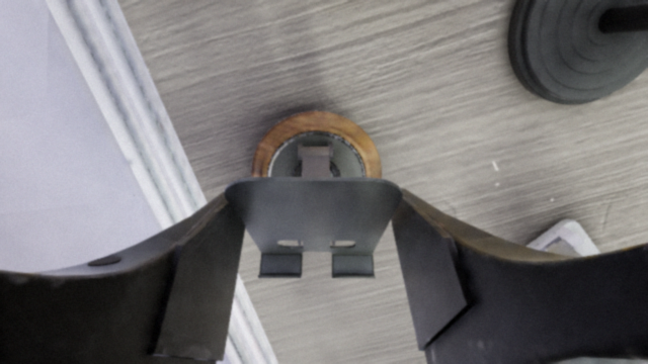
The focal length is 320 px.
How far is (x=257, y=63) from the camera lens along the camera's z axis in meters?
0.232

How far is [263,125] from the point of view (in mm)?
248

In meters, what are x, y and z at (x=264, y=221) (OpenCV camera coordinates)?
(-0.027, 0.018, 0.146)

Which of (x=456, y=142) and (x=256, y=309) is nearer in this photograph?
(x=456, y=142)

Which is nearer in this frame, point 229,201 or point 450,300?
point 450,300

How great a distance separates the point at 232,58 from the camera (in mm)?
230

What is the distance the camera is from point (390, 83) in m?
0.242

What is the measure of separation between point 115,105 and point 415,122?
25.1 centimetres

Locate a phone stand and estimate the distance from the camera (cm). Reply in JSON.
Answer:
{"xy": [317, 164], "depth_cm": 20.3}

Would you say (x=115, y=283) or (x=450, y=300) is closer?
(x=115, y=283)

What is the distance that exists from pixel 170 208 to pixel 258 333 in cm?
16.6

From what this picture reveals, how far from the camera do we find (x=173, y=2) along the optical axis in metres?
0.215

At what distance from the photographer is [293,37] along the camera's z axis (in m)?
0.227

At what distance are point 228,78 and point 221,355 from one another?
186 mm

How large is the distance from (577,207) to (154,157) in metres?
0.394

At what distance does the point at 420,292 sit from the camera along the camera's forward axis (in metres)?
0.114

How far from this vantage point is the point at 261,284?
30.2 cm

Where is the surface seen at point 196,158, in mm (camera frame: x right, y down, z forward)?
(-101, -19, 255)
